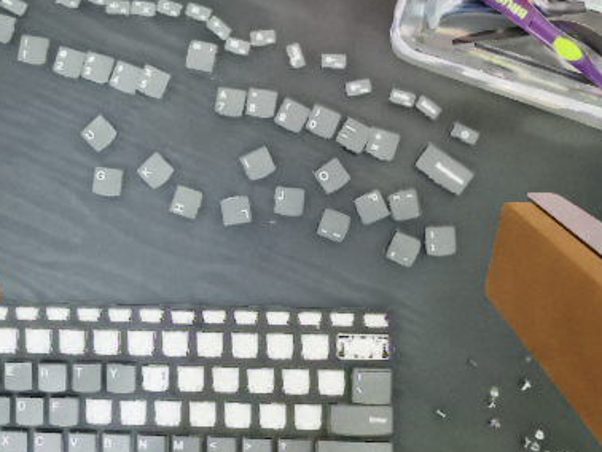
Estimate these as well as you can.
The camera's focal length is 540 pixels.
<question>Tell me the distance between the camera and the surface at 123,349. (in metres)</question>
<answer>0.29</answer>
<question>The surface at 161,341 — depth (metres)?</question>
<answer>0.29</answer>
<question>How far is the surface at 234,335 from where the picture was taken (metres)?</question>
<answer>0.29</answer>
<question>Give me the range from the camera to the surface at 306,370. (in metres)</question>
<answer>0.30</answer>
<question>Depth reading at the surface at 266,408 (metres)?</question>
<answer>0.30</answer>
